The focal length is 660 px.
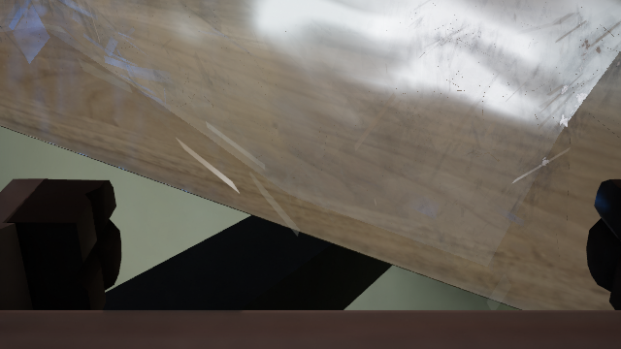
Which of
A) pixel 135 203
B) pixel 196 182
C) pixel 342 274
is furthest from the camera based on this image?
pixel 135 203

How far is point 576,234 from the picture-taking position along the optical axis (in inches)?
13.01

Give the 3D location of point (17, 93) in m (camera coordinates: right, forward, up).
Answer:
(-0.231, 0.523, 0.064)

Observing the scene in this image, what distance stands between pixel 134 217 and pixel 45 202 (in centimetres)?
173.9

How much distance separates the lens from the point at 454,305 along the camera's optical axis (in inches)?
53.41

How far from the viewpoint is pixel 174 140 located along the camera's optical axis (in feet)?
1.481

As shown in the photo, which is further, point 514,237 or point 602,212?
point 514,237

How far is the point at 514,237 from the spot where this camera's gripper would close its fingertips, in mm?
258

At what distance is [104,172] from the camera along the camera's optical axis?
1790 mm

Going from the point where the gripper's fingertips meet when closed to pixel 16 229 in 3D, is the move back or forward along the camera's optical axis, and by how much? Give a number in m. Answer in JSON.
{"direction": "back", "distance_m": 0.020}

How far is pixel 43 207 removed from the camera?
0.307 ft

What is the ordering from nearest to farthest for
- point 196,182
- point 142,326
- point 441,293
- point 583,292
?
point 142,326 → point 583,292 → point 196,182 → point 441,293

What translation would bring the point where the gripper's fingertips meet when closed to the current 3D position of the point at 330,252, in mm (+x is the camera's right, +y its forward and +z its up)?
(20, 815, -102)

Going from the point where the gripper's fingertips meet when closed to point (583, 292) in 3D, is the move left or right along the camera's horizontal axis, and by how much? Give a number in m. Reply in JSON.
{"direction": "right", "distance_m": 0.131}

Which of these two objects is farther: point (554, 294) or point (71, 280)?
point (554, 294)

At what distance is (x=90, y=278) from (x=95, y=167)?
1.794 meters

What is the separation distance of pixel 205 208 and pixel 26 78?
1137mm

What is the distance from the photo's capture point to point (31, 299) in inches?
3.74

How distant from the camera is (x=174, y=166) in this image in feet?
1.502

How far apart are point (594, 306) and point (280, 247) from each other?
1.943 ft

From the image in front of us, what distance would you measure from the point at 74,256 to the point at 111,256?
0.044 ft

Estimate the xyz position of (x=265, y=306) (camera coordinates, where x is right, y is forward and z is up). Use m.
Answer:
(-0.054, 0.795, -0.159)

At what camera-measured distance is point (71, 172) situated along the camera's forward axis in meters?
1.859

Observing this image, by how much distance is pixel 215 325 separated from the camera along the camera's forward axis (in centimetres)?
5.5

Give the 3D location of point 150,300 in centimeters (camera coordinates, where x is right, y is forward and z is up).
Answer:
(-17.9, 74.5, -14.1)

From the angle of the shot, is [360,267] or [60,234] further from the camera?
[360,267]
